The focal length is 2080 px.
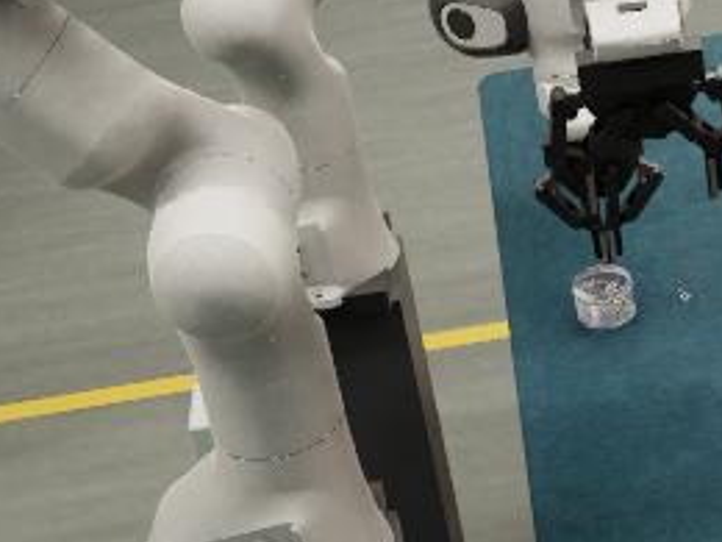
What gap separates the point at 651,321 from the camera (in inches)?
80.15

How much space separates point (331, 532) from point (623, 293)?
0.459m

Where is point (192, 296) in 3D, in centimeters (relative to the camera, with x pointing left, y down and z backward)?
(12.2, 1.8, -152.0)

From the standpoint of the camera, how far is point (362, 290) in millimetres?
2153

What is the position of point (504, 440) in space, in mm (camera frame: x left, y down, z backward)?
(-220, 259, -3210)

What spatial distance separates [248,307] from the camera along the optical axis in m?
1.529

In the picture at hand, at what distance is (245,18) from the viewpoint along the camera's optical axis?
1.957 m

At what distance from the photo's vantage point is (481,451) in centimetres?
319.7

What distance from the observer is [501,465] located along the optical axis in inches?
124.25

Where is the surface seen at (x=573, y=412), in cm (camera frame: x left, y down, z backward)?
(-19.6, 13.0, -192.7)

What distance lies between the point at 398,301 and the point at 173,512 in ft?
1.609

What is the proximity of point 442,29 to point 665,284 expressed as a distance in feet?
1.225

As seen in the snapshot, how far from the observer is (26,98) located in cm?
152.5

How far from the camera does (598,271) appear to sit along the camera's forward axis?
2.069 m

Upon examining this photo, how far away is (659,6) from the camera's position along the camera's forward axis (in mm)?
1458
